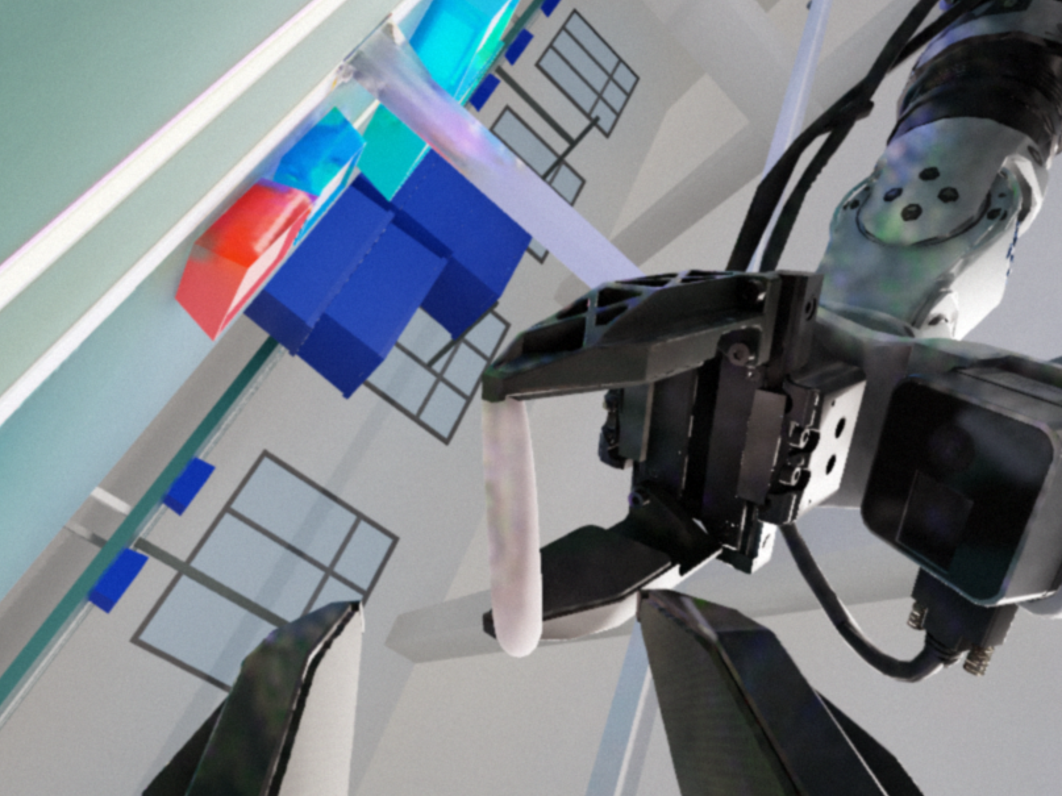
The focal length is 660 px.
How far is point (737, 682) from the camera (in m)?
0.069
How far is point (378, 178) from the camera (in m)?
1.308
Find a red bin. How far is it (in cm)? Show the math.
Position in the image: (207, 265)
Opposite edges: (186, 312), (292, 187)
Span in the image = sqrt((292 - 186)^2 + (312 - 187)^2) = 164 px
True span ≈ 18.6 cm
Distance = focal length * true span / span in the image = 660 * 18.6 / 164 = 74.9 cm
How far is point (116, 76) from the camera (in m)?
0.352
